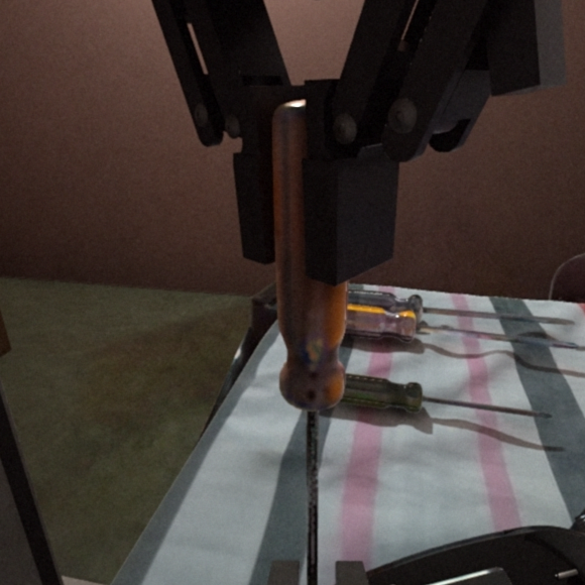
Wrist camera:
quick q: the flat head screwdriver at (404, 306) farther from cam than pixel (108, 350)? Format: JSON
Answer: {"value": false}
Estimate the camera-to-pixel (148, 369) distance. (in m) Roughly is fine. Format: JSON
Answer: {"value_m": 1.5}
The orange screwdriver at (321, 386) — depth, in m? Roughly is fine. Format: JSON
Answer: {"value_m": 0.1}
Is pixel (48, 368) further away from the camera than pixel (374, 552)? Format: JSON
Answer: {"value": true}
